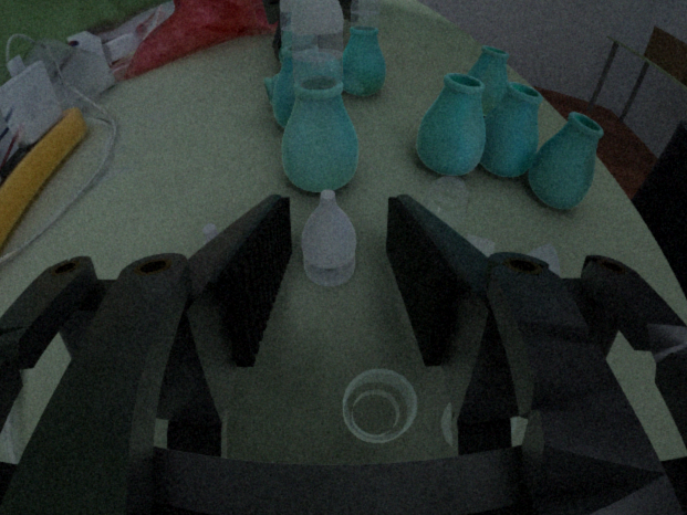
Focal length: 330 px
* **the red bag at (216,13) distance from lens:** 12.1 inches
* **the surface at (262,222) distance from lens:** 3.1 inches
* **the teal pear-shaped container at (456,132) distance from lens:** 5.7 inches
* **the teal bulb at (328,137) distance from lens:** 5.2 inches
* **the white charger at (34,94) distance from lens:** 5.9 inches
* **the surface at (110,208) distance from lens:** 6.1 inches
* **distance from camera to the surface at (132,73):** 11.8 inches
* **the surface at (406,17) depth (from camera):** 18.6 inches
